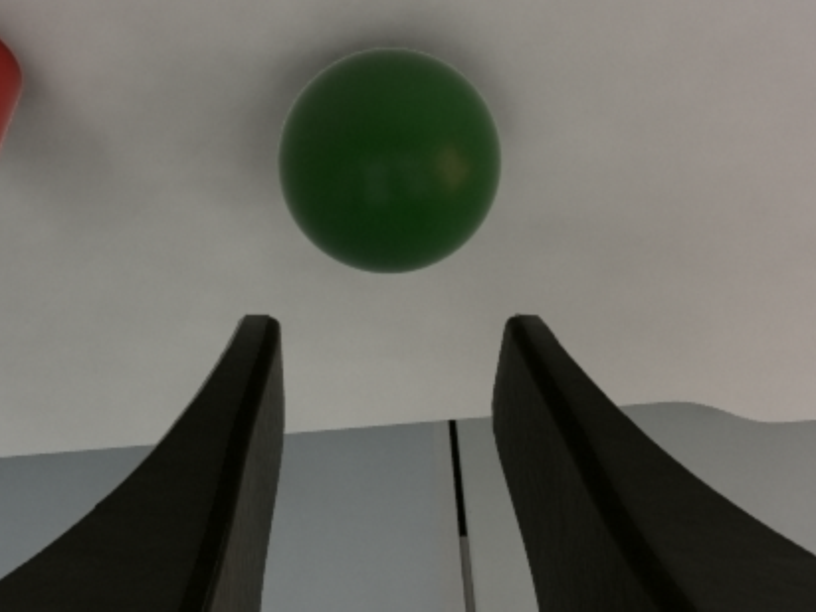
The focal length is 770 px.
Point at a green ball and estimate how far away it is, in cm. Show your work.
Location: (410, 149)
Edges: (277, 160), (503, 160)
Span in the image = 503 - 277 = 226 px
True span ≈ 4.2 cm
Distance = focal length * true span / span in the image = 770 * 4.2 / 226 = 14.3 cm
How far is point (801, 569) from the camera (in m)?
0.073
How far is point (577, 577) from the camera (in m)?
0.093
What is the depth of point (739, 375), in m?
0.273
